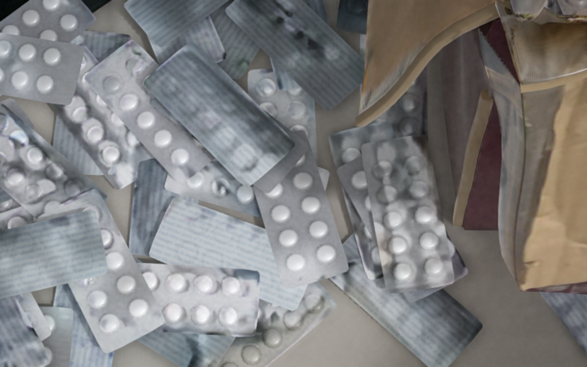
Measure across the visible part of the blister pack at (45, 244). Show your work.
Real span ≈ 3.4 cm
Endpoints: (40, 221), (55, 286)
Span in pixels = √((55 − 40)² + (286 − 221)²) = 67 px
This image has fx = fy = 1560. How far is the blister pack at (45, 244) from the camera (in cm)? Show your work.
Depth = focal length × real span / span in pixels = 1560 × 3.4 / 67 = 79.2 cm
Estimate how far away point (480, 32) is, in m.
0.499
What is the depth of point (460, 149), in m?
0.753
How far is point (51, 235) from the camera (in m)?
0.773
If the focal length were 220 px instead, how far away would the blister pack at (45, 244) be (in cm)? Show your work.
Depth = focal length × real span / span in pixels = 220 × 3.4 / 67 = 11.2 cm
